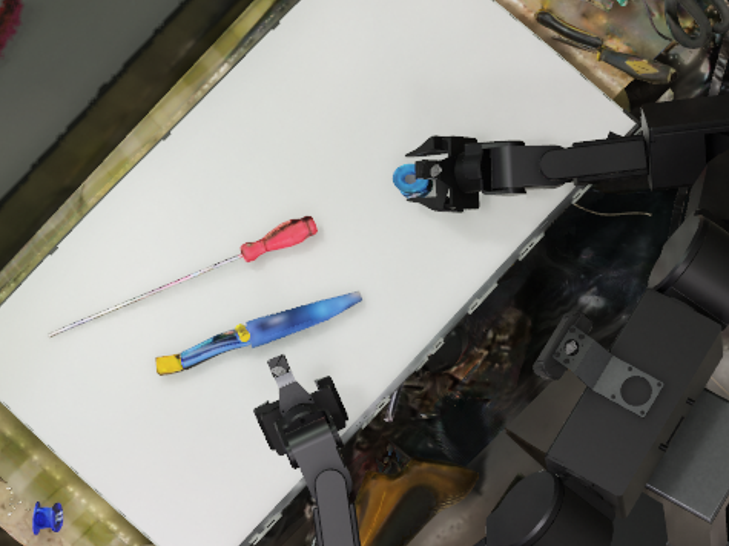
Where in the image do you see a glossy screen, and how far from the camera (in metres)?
[6,151], 4.463 metres

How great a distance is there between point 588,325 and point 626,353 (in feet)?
0.213

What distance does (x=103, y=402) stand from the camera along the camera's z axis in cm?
447.9

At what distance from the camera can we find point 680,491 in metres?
4.057

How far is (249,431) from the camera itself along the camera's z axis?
14.575 feet

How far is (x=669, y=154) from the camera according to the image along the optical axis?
14.245 ft

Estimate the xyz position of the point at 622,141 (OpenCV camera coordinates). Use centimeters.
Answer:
(35.7, -18.2, 435.1)

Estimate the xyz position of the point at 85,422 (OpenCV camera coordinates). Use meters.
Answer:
(-0.397, 0.213, 4.473)

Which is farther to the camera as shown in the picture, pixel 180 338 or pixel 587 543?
pixel 180 338

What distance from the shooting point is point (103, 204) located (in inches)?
180.00

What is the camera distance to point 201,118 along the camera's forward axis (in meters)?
4.597

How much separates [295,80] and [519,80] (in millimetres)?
329

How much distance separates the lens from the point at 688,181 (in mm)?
4365

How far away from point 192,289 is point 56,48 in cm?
40.0

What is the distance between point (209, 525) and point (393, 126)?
641mm

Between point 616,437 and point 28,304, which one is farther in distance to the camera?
point 28,304

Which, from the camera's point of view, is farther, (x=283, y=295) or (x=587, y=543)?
(x=283, y=295)

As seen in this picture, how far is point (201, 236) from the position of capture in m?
4.540
